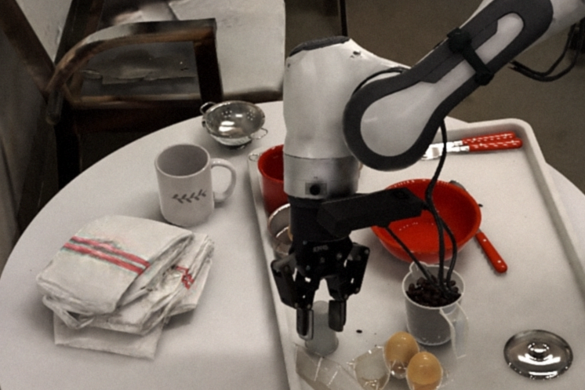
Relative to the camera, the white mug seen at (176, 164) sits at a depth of two hundred eleven centimetres.
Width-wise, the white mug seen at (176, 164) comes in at twelve centimetres.
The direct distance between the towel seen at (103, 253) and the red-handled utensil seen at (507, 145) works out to sixty-seven centimetres.
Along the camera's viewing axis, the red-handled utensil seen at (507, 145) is two hundred twenty centimetres out.
